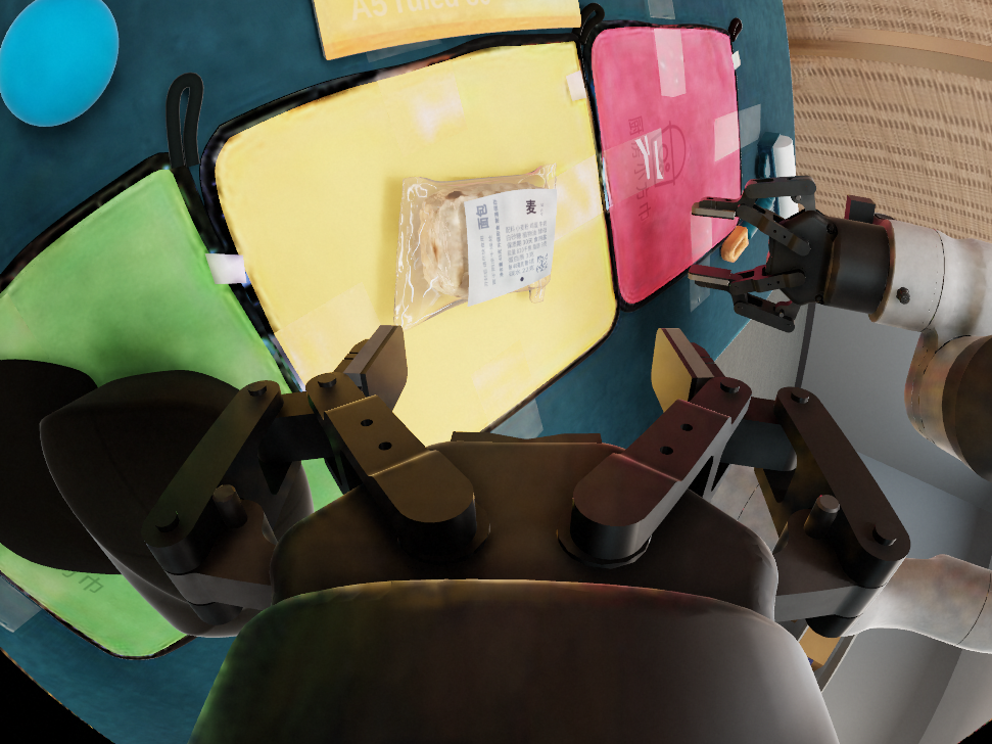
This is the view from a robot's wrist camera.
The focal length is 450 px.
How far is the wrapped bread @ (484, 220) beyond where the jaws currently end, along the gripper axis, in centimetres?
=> around 12.4 cm
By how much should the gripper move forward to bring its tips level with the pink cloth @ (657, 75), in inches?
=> around 12.2 in
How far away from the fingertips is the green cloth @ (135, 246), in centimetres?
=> around 21.1 cm
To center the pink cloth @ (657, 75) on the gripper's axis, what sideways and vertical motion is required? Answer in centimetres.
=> 12.2 cm to the right and 14.6 cm up
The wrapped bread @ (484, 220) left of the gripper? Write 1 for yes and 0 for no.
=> 1
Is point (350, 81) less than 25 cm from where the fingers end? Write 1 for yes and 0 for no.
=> 1
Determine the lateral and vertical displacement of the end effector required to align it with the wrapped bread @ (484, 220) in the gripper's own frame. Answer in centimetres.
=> 2.8 cm to the left and 2.3 cm up
